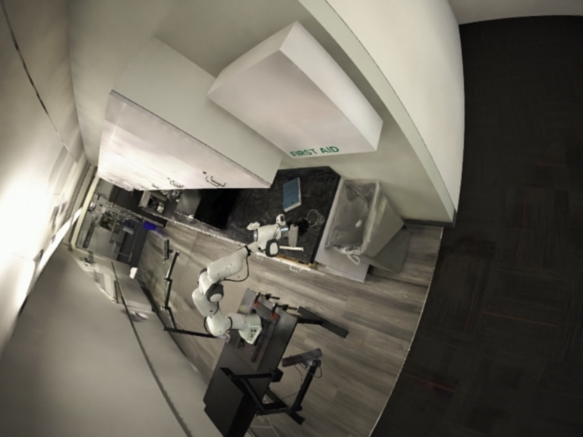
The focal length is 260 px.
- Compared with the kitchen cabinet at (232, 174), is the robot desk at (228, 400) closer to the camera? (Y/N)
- N.
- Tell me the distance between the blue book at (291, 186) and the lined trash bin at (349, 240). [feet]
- The Euclidean distance from the blue book at (291, 186) to the lined trash bin at (349, 240) measures 1.9 ft.
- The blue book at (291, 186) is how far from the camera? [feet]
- From the lens, the blue book at (291, 186) is about 6.4 ft away.
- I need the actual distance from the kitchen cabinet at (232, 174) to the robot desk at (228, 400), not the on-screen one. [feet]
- The robot desk at (228, 400) lies at a distance from the kitchen cabinet at (232, 174) of about 5.2 ft.
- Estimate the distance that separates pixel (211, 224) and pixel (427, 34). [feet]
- Straight-line distance, pixel (211, 224) to pixel (427, 34): 7.8 ft.
